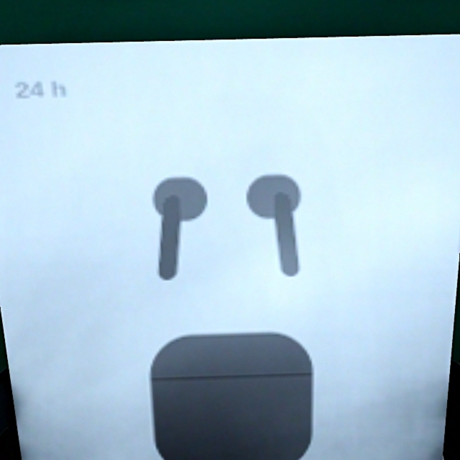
[request] Given the gripper's current pointing direction, how far ahead of the fingertips is pixel (424, 206) (centimetres)?
[reply] 0.6
[request] Does the end effector have to travel left to line up with pixel (333, 46)? (yes/no)
[reply] No
[request] Would the tool's pointing direction hit within 4 centimetres of pixel (243, 50)? (yes/no)
[reply] No
[request] lateral delta fingertips to pixel (424, 206)
Use centimetres. Positive means right.
[reply] 3.9
